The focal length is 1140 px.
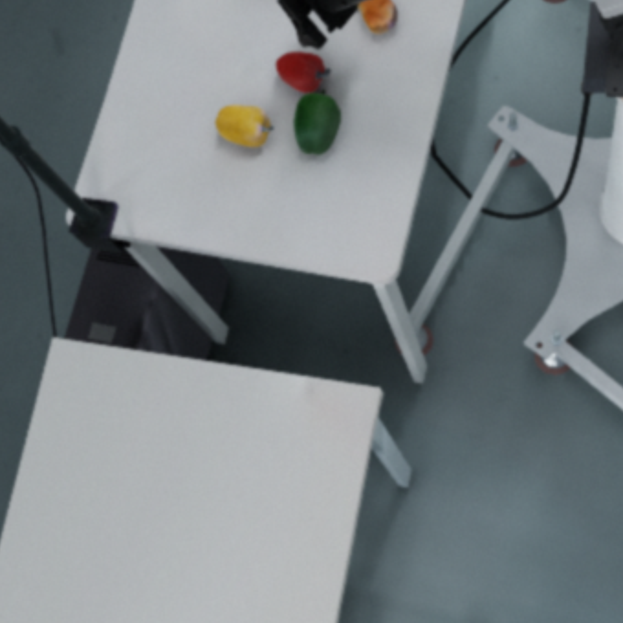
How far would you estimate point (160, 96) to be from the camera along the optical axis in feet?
6.661

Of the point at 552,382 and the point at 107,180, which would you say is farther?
the point at 552,382

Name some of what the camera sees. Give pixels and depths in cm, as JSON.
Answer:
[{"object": "red pepper", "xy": [310, 66], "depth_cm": 192.8}, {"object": "yellow pepper", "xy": [255, 131], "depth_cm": 190.6}, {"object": "green pepper", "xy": [323, 127], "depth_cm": 188.9}]

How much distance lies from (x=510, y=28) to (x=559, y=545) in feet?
4.132

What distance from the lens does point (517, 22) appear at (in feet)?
9.379

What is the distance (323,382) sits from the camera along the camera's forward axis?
6.202 feet

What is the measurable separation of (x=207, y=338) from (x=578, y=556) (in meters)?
0.972

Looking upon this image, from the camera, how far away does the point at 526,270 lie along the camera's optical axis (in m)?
2.665

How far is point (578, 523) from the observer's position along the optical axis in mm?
2473

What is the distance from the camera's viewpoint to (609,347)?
2576 millimetres

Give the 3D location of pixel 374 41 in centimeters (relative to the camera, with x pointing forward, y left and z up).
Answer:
(198.1, -10.7, 46.2)

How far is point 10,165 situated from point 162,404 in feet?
4.381

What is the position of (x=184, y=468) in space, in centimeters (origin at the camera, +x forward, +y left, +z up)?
(189.0, 21.4, -26.3)

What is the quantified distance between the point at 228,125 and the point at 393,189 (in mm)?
297

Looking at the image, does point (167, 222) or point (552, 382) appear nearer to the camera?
point (167, 222)

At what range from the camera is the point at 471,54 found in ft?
9.373

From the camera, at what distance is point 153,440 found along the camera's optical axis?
1.915 meters

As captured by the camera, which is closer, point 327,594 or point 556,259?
point 327,594
